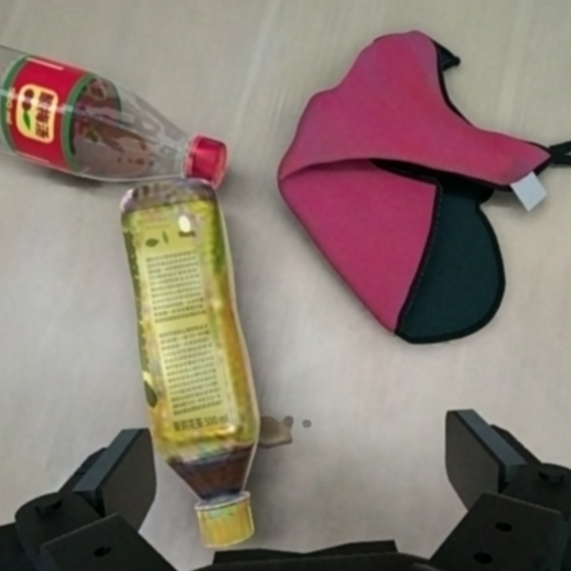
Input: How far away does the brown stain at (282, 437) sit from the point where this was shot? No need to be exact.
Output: 32 cm
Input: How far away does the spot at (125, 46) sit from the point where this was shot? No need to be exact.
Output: 39 cm
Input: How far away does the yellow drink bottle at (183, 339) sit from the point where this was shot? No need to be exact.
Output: 28 cm
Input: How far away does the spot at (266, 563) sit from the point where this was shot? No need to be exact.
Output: 8 cm
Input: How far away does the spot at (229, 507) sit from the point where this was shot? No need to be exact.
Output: 27 cm
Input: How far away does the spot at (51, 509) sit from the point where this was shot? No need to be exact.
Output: 10 cm
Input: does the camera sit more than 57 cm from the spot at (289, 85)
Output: no
